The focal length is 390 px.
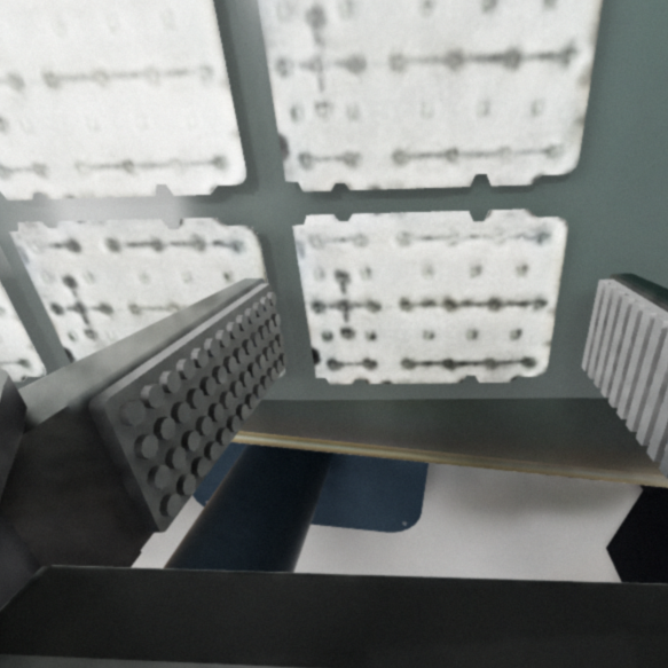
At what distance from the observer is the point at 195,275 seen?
0.12 m

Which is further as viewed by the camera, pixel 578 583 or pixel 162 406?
pixel 162 406

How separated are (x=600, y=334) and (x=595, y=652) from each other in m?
0.08

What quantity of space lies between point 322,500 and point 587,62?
904 millimetres

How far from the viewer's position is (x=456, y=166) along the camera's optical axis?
94 millimetres

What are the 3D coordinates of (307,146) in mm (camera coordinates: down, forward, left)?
(-42, 101, 3)

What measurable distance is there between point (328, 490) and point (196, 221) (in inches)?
32.86

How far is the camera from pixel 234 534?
0.49 metres

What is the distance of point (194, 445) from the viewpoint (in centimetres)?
6.4

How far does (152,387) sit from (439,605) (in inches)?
1.86

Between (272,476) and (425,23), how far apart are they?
0.58 metres

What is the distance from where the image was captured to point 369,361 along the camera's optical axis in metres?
0.12

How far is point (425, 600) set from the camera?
0.065 feet

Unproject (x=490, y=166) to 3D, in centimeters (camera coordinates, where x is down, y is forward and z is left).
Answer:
(-3.8, 9.2, -3.9)

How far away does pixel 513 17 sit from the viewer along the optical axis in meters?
0.08

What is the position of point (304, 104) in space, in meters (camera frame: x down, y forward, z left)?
(-0.050, 0.098, 0.004)

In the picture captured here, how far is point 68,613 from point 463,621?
0.073 ft

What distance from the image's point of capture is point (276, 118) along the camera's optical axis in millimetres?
100

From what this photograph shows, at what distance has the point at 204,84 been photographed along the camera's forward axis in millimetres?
102
